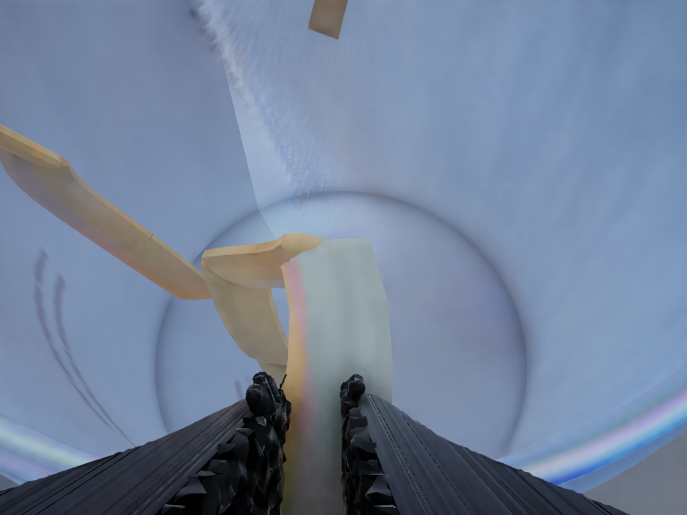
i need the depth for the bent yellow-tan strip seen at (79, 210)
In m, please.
~0.238 m
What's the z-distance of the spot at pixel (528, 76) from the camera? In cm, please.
~38.0 cm
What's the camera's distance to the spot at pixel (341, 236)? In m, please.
~0.539 m
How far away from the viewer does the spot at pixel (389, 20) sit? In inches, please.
~15.9 in
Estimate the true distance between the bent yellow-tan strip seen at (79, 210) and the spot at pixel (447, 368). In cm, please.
~31.5 cm
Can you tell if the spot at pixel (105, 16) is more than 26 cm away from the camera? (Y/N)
Y
